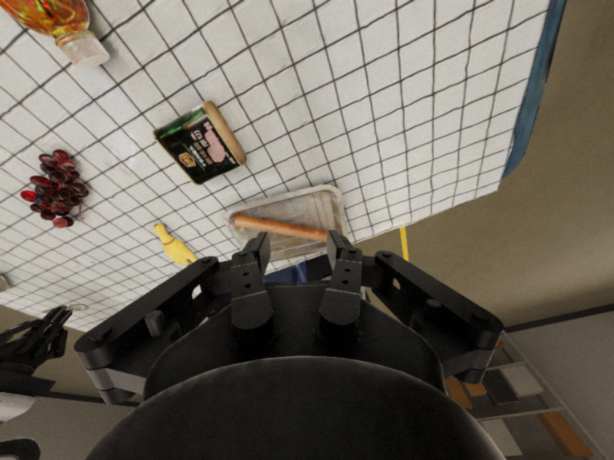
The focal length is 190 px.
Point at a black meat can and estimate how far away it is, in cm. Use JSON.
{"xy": [189, 143], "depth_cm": 27.5}
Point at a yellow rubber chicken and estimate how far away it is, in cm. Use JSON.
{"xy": [173, 246], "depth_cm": 43.5}
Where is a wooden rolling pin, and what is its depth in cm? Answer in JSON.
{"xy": [253, 223], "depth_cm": 40.3}
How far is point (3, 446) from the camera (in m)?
0.323
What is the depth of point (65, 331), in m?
0.466
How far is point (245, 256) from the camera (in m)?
0.108
